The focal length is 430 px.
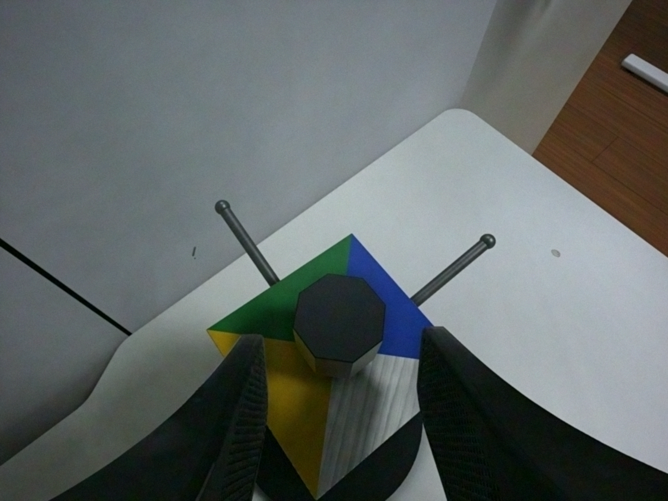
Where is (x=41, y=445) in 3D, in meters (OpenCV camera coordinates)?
(-0.206, 0.138, 0.303)

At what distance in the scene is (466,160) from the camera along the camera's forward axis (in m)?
0.428

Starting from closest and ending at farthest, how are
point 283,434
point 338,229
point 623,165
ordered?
point 283,434 → point 338,229 → point 623,165

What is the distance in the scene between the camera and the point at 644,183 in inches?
53.23

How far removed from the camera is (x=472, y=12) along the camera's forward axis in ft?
1.167

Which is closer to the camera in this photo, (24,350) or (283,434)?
(283,434)

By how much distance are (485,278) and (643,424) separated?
152mm

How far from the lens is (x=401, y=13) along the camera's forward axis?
0.293 m

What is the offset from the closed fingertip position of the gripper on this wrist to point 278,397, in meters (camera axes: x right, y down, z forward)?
(-0.021, 0.018, 0.020)

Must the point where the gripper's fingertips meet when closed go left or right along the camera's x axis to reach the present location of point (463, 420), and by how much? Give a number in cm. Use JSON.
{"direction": "right", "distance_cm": 2.2}

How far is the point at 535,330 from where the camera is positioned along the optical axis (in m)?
0.350

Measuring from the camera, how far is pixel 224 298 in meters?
0.356

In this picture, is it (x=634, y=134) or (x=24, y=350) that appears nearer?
(x=24, y=350)

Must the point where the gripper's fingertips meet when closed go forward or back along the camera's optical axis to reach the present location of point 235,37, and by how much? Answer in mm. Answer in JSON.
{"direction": "forward", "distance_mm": 97}

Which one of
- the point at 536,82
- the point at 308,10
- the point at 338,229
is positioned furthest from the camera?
the point at 536,82

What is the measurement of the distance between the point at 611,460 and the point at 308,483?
3.55 inches

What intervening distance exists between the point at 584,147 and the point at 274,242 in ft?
4.572

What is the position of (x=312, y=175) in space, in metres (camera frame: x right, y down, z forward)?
(-0.018, -0.063, 0.364)

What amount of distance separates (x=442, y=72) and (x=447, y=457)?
0.373 metres

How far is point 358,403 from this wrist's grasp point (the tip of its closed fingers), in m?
0.028

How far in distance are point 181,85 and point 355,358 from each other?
17.0 cm

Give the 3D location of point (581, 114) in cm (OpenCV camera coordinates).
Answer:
(85.1, -46.7, 148.1)

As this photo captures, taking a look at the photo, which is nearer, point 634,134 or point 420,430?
point 420,430

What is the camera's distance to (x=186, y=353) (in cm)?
33.5

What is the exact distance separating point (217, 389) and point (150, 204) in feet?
0.649

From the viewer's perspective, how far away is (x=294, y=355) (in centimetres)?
14.4

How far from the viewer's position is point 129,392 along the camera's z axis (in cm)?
32.1
